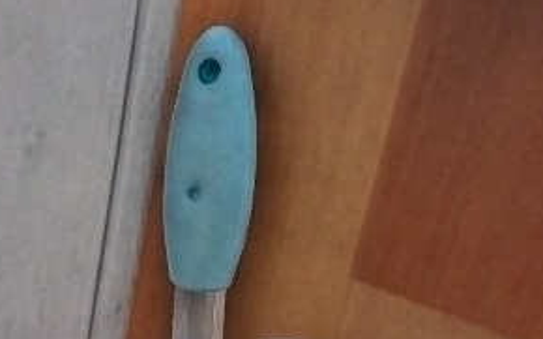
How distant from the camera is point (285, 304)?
0.359ft

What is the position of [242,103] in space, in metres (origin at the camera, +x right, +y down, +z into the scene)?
(-0.006, -0.012, 0.099)

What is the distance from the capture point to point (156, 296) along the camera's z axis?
0.12 m

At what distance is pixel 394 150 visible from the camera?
98mm

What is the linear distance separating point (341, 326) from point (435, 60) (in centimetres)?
5.1

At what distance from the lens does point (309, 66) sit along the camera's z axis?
0.10 metres

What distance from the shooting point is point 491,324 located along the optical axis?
94mm

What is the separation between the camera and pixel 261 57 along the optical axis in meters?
0.11

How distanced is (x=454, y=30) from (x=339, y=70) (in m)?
0.02

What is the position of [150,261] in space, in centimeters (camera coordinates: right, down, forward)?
(-2.9, 2.2, 12.3)

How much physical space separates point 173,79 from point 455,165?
0.192 feet

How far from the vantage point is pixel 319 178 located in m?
0.10

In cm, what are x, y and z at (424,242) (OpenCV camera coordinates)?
(2.5, 1.3, 9.7)

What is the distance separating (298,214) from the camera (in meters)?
0.11

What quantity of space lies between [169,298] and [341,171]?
51 millimetres

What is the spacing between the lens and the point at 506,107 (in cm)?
9.1

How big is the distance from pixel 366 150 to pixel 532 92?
26mm
